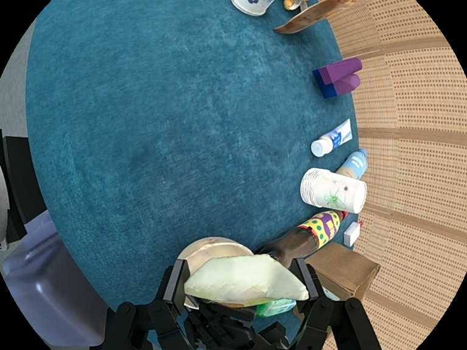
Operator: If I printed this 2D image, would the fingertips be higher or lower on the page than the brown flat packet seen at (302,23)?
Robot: lower
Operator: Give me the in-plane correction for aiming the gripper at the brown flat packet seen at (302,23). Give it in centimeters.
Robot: 12.2 right; 29.2 up
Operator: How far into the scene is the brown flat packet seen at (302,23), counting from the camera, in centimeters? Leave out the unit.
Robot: 21.5
